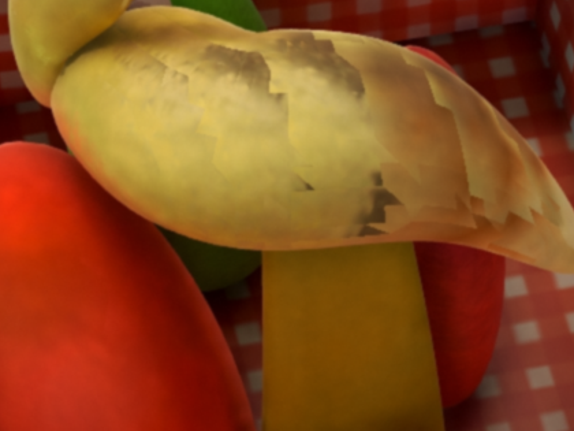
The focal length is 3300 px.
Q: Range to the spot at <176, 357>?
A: Its depth is about 0.570 m.
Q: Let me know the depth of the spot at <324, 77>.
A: 0.535 m.
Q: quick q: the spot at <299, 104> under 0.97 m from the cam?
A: yep
